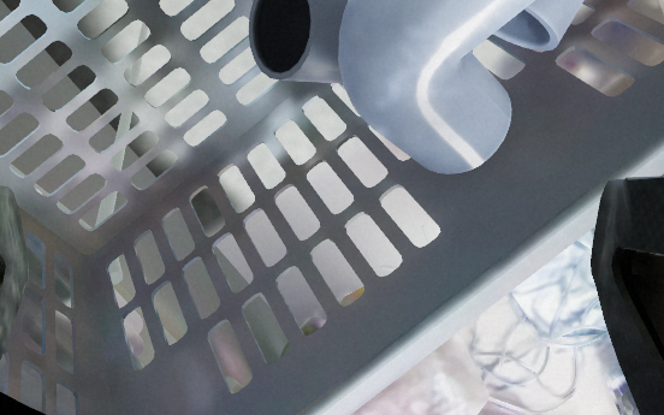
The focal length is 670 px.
> the depth at the grey plastic basket located at (454, 274)? [inches] Digits only.
10.0
> Okay, the grey elbow fitting located at (387, 67) versus the surface at (153, 215): which one's closer to the camera?
grey elbow fitting located at (387, 67)
> Does the surface at (69, 225) appear closer to the camera than the surface at (504, 191) in this picture? True or false?
false
> For my depth test, please say which of the surface at (562, 16) and the surface at (90, 166) is the farther object.
surface at (90, 166)
> How far does the camera sit from the surface at (270, 378)? [inches] Digits only.
10.5
> Is the surface at (391, 29) more distant from the camera than 4 inches? True or false?
true
